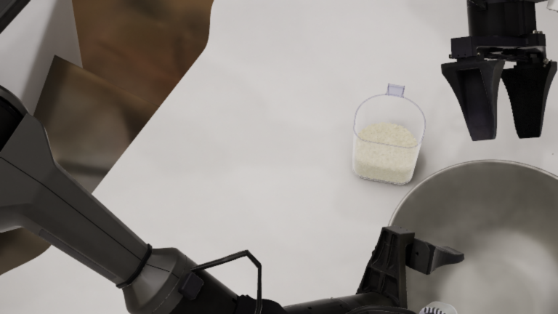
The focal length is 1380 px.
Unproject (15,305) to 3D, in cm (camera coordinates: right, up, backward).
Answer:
(-25.2, -14.2, -132.1)

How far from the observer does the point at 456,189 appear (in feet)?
4.371

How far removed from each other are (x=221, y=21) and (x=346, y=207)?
27.1cm

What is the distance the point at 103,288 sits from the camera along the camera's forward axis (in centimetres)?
133.3

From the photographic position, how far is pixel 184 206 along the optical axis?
1386 mm

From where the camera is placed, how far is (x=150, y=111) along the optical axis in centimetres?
205.8

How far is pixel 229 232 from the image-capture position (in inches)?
53.96

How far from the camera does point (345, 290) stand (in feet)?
4.389

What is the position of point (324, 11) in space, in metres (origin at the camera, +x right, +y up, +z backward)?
(0.050, 0.160, -1.527)

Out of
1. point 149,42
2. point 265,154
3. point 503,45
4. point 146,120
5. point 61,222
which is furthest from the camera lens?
point 149,42

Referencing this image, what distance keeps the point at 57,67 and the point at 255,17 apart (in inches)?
25.86

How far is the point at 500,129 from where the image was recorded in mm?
1446

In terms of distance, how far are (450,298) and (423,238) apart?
64 mm

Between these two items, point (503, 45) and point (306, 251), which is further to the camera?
point (306, 251)

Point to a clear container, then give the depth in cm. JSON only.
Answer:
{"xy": [379, 160], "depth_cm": 136.7}

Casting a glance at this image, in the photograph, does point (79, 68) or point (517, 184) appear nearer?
point (517, 184)

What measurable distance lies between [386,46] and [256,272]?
314mm

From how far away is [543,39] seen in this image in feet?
4.123
